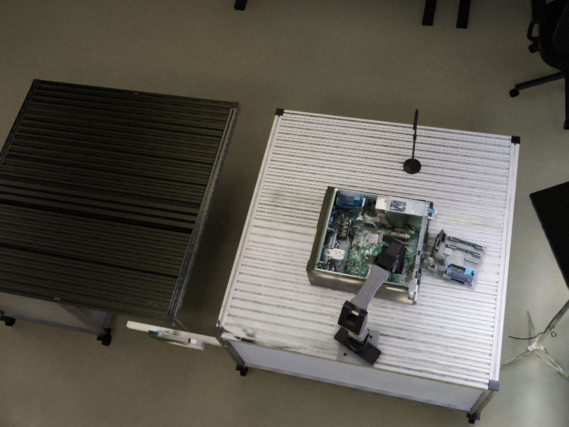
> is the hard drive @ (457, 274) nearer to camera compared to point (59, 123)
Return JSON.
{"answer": true}
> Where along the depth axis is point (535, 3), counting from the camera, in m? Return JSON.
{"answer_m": 3.43}
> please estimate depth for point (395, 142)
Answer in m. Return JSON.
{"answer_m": 3.18}
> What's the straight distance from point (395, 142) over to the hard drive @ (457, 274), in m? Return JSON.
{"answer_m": 0.76}
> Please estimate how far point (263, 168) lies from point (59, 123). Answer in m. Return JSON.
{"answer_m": 1.17}
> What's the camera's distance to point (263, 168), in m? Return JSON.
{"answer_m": 3.21}
